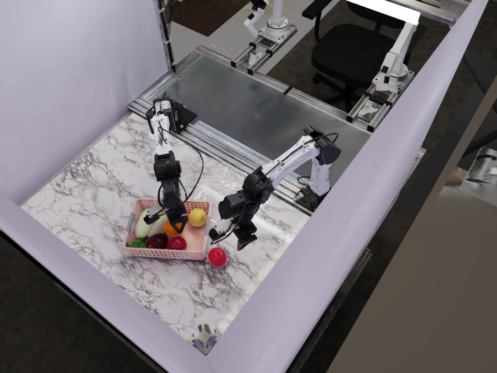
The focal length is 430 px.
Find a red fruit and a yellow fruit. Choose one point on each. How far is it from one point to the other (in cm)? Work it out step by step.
Red fruit: pixel (214, 260), depth ≈ 151.2 cm
Yellow fruit: pixel (197, 216), depth ≈ 159.8 cm
Offset in the image plane ≈ 16.2 cm
Depth offset = 159.8 − 151.2 = 8.6 cm
Straight-line distance = √(offset in the image plane² + depth offset²) = √(16.2² + 8.6²) = 18.3 cm
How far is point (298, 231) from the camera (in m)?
1.630
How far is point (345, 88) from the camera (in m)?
2.864
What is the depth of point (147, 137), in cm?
191.8
